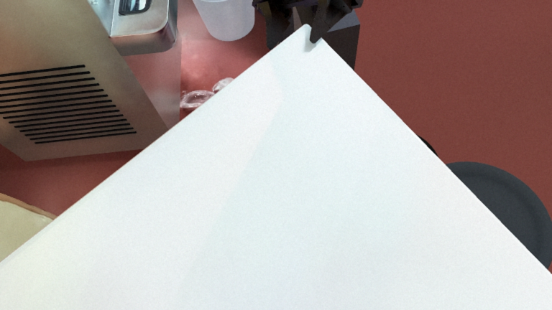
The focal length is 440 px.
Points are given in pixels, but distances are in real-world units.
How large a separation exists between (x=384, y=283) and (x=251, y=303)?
168mm

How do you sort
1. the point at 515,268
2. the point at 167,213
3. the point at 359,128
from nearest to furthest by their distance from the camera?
the point at 515,268, the point at 359,128, the point at 167,213

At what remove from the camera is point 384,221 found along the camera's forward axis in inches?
21.41

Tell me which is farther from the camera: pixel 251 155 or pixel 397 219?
pixel 251 155

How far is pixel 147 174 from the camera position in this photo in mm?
659

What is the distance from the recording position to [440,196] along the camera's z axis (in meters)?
0.54

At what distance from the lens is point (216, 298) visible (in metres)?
0.57

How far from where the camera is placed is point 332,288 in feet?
1.75

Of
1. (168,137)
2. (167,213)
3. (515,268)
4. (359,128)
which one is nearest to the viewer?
(515,268)

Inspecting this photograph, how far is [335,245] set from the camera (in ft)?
1.81

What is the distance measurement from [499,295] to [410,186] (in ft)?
0.51

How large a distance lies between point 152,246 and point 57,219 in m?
0.18

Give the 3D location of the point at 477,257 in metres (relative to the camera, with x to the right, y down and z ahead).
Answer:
(0.231, 0.118, 0.503)

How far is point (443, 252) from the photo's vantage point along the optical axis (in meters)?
0.51

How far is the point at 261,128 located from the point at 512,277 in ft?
1.19

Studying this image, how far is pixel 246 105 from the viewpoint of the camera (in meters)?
0.65

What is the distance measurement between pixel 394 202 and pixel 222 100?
0.29 meters

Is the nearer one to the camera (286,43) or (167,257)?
(167,257)

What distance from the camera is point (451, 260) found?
509mm

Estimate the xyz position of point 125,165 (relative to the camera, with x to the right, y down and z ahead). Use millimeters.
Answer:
(-232, 16, 675)

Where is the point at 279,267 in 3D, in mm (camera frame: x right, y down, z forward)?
(5, 144, 561)

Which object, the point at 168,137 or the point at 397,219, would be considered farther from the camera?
the point at 168,137

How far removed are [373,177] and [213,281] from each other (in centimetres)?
25.0
